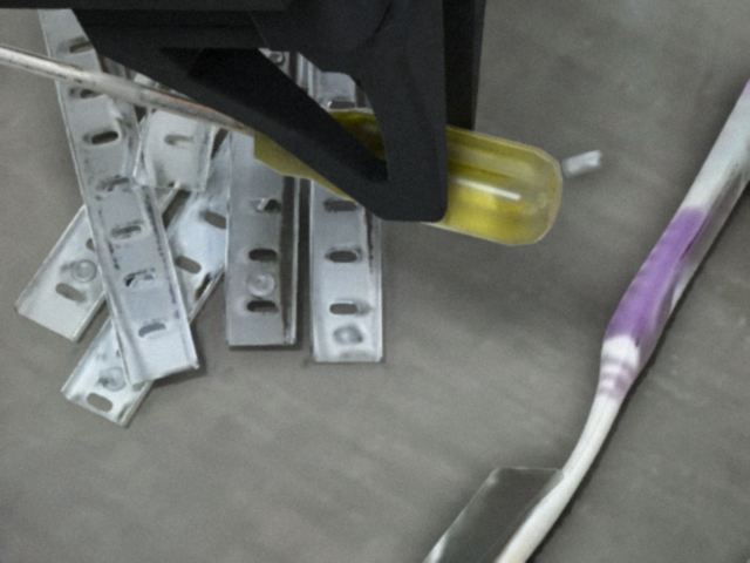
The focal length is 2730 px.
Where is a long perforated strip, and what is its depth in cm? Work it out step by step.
Pixel: (273, 228)
Edges: (226, 237), (297, 239)
Size in pixels = sqrt((297 - 226)^2 + (239 - 237)^2) = 71 px
Real size: about 1.6 cm
Depth = focal length * real size / size in pixels = 2730 * 1.6 / 71 = 61.5 cm
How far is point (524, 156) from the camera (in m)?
0.532
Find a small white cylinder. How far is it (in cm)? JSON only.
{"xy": [595, 160], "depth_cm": 62.8}
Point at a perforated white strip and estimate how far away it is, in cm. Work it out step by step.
Pixel: (338, 339)
Edges: (309, 270), (380, 270)
Size in pixels = 380 - 309 = 71 px
Real size: about 1.6 cm
Depth = focal length * real size / size in pixels = 2730 * 1.6 / 71 = 61.5 cm
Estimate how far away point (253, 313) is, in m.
0.612
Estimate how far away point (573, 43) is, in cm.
64.6
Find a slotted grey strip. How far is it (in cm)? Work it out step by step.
Pixel: (185, 162)
Edges: (139, 145), (210, 159)
Size in pixels = sqrt((210 - 139)^2 + (159 - 145)^2) = 72 px
Real size: about 1.7 cm
Depth = focal length * real size / size in pixels = 2730 * 1.7 / 72 = 64.5 cm
